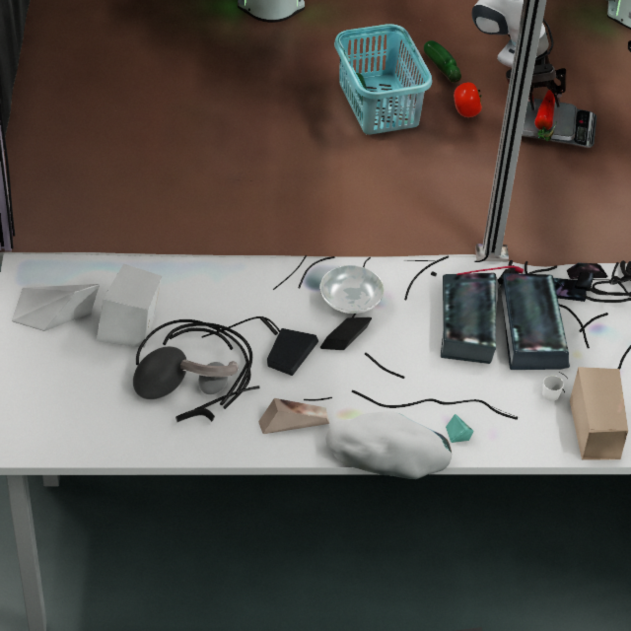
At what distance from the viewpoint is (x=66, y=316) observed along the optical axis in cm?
370.5

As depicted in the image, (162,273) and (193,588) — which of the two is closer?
(162,273)

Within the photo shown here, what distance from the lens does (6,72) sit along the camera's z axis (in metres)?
4.163

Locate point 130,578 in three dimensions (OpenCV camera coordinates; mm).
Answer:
(-465, 661, 4100)

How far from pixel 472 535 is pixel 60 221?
133.4 cm

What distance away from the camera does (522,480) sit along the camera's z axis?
4.371 m

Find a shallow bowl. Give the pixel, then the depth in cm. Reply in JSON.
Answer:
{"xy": [350, 282], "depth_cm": 383.2}

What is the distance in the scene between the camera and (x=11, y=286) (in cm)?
378.7

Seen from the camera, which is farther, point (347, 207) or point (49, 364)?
point (347, 207)

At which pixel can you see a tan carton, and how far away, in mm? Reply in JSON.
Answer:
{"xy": [607, 426], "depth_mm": 3447}

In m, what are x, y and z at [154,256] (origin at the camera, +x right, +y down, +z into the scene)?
(-0.383, -0.140, 3.876)

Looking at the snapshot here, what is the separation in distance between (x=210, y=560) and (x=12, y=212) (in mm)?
1024

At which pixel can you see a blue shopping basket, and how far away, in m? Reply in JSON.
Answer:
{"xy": [375, 78], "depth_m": 4.378}

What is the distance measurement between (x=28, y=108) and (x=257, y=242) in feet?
2.524

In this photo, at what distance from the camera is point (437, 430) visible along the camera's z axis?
3543mm

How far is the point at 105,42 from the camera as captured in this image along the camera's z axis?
4438 mm

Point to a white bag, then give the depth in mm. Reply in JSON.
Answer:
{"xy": [378, 451], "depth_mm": 3409}

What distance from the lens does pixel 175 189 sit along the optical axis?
4.040 m

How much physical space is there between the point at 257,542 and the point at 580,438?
103.7 cm

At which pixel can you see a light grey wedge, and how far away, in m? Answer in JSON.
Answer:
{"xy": [66, 304], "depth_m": 3.689}

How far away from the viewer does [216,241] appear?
12.860 ft

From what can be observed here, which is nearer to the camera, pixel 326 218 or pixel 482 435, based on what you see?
pixel 482 435
